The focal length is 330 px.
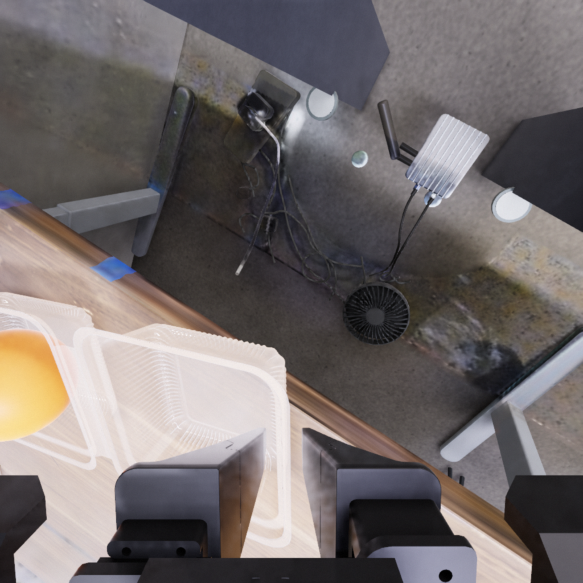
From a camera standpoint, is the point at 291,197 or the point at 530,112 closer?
the point at 530,112

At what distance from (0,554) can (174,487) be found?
0.117 feet

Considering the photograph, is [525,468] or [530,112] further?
[525,468]

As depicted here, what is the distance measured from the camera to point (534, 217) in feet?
2.79

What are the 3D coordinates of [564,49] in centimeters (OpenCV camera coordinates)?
(59.6, -52.7, 71.0)

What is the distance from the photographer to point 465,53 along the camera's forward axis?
2.520ft

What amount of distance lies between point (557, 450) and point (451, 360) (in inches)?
18.22

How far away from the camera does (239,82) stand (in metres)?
0.97

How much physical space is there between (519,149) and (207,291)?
3.557 ft

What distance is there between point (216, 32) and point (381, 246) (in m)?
0.83

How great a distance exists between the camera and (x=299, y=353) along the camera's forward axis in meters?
1.29

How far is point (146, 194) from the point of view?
1123 millimetres

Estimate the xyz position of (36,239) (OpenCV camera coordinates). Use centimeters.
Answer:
(-17.5, -3.6, 22.3)

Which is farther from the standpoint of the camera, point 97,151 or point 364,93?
point 97,151

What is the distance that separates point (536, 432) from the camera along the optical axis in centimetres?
108.4

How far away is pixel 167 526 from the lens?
8.8cm

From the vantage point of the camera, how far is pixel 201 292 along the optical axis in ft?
4.40
